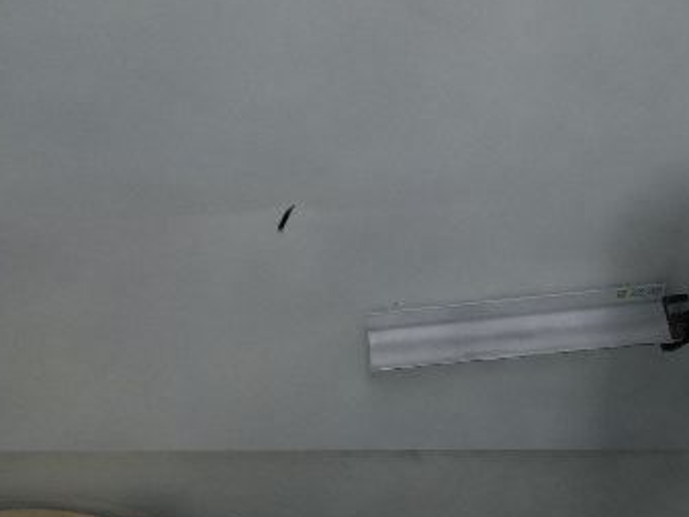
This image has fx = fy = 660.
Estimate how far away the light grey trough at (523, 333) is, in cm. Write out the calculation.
Actual span: about 5.9 cm
Opposite edges: (520, 298), (526, 355)
Span in pixels = sqrt((526 - 520)^2 + (355 - 298)^2) = 57 px
Depth = focal length * actual span / span in pixels = 660 * 5.9 / 57 = 68.3 cm
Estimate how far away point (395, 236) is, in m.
0.623
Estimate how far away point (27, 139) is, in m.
0.550
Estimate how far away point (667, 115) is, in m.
0.556
